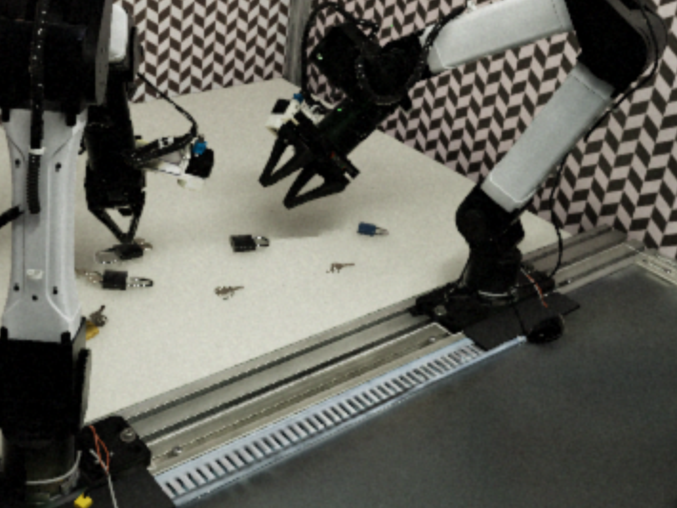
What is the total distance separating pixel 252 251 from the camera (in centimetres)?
120.6

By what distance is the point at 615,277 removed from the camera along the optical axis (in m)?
1.28

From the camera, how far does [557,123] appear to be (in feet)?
3.38

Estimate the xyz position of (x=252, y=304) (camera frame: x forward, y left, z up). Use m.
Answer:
(1.107, 0.104, -0.060)

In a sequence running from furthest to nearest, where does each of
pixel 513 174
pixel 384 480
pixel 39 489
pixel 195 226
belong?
pixel 195 226 > pixel 513 174 > pixel 384 480 > pixel 39 489

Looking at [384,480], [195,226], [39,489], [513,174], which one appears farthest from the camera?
[195,226]

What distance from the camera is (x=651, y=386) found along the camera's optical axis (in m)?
1.08

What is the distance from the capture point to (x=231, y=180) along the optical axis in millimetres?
1382

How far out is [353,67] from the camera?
1138 millimetres

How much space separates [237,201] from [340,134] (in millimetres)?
251

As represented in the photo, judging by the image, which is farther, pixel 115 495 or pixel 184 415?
pixel 184 415

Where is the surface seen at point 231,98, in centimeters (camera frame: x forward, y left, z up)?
(167.0, 19.7, 28.8)

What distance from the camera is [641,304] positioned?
4.048 feet

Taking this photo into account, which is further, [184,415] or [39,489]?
[184,415]

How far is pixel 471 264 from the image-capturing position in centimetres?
115.7

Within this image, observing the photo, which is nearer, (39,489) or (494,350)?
(39,489)

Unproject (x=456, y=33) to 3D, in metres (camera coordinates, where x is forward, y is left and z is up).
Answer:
(1.048, -0.135, 0.252)

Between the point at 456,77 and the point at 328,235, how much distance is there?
44.4 centimetres

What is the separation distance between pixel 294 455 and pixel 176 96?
36.12 inches

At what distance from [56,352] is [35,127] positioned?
190 millimetres

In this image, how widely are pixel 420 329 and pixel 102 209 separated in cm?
39.9

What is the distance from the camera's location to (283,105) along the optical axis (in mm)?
1217

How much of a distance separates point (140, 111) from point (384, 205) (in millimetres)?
487
